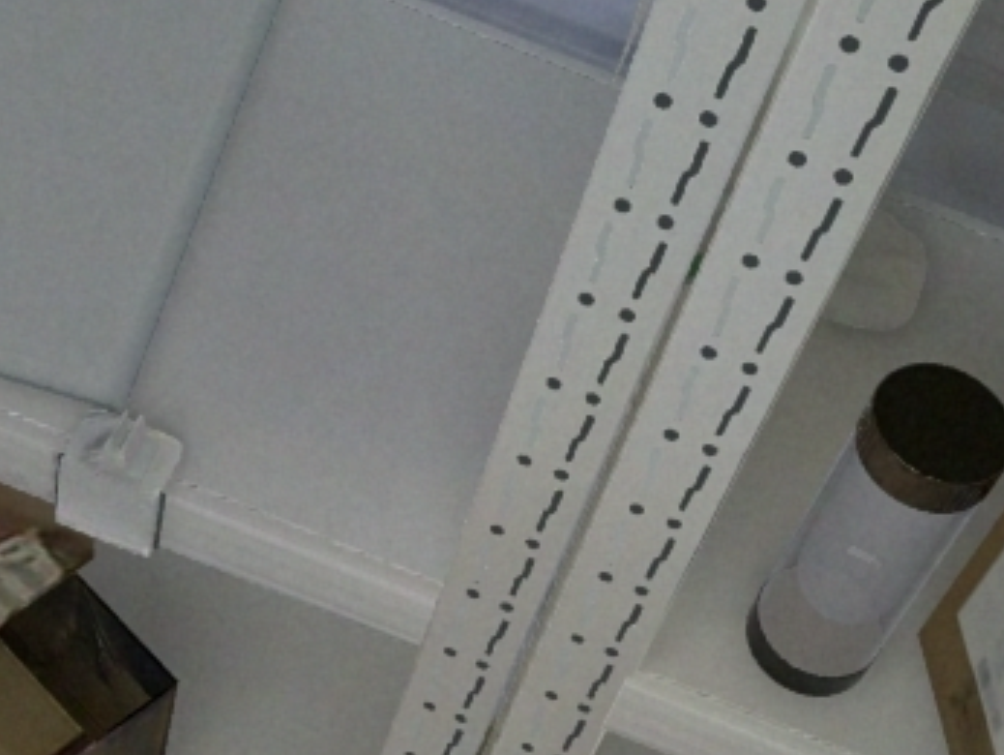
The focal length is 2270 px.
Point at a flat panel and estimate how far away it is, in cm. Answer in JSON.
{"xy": [7, 178], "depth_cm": 123.2}
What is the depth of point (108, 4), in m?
1.319
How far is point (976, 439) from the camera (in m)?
1.007
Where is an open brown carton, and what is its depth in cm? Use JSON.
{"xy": [56, 660], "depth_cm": 172.1}
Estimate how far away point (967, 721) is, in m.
1.123
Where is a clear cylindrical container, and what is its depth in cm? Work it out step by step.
Location: (851, 579)
Edges: (789, 541), (906, 609)
Size in pixels = √((906 − 789)² + (609 − 541)²) = 135 px
Actual size ≈ 6.4 cm
Distance = focal length × actual size / size in pixels = 2270 × 6.4 / 135 = 107.6 cm
